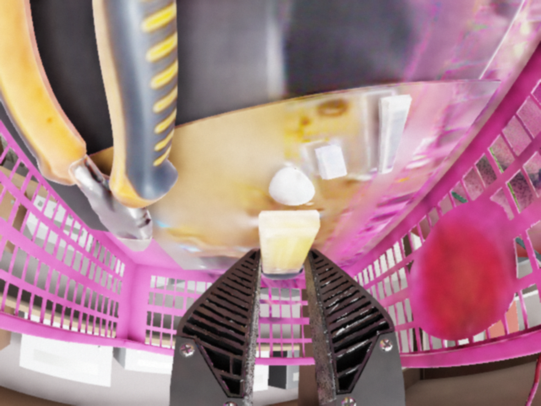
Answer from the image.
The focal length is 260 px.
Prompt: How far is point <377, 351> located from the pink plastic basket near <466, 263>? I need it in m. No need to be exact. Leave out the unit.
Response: 0.09

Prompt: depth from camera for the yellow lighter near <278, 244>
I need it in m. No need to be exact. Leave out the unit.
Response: 0.09

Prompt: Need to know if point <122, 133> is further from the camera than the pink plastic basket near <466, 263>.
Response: No

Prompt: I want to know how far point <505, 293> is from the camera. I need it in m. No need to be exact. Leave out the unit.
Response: 0.09

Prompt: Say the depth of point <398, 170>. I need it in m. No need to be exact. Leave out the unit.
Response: 0.10

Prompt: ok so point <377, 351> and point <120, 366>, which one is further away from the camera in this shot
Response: point <120, 366>

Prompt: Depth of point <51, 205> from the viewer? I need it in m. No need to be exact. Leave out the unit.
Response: 0.80

